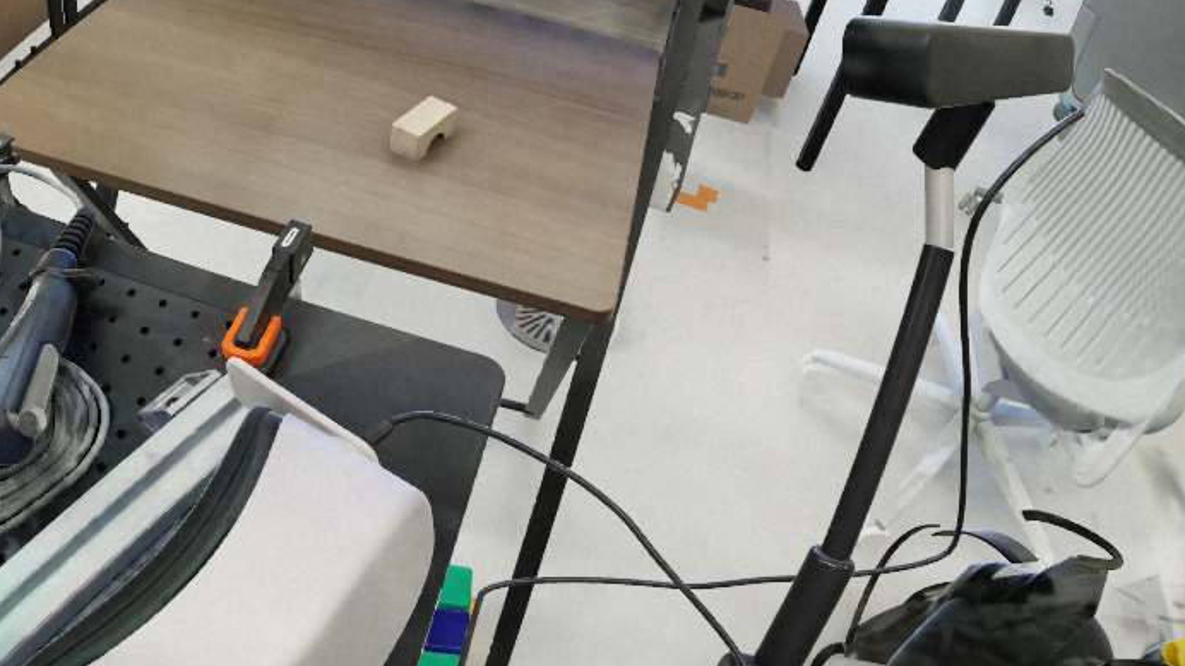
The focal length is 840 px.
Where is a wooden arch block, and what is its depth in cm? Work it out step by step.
Location: (428, 113)
Opposite edges: (393, 152), (451, 104)
Size in pixels = sqrt((451 - 393)**2 + (152 - 104)**2) = 75 px
Actual size ~ 7.0 cm
Distance = focal length * actual size / size in pixels = 840 * 7.0 / 75 = 78.4 cm
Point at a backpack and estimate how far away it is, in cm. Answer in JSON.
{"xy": [944, 646], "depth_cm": 105.0}
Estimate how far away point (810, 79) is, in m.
2.60
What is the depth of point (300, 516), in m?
0.28
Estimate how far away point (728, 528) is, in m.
1.32
